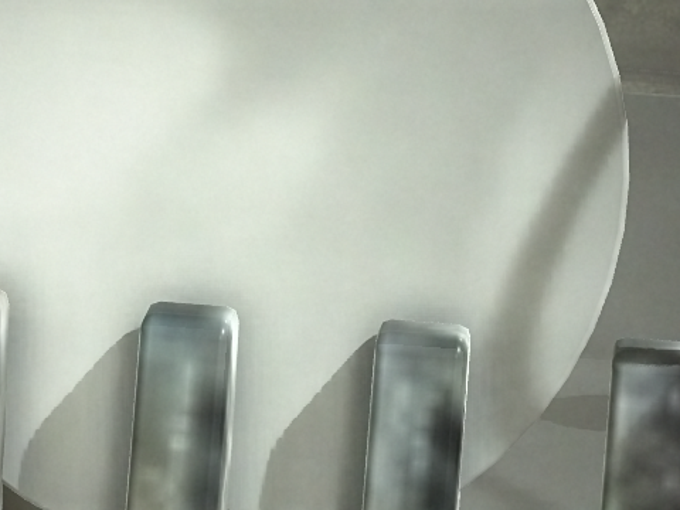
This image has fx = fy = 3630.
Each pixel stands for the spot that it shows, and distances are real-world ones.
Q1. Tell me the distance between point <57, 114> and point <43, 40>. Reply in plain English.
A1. Roughly 1.2 centimetres.

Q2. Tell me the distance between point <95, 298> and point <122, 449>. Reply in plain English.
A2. Roughly 2.6 centimetres.

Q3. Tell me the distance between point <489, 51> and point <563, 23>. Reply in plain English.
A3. Roughly 1.3 centimetres.

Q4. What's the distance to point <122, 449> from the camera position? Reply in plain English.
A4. That's 60.3 centimetres.

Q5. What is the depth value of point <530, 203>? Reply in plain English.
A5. The depth is 59.4 centimetres.

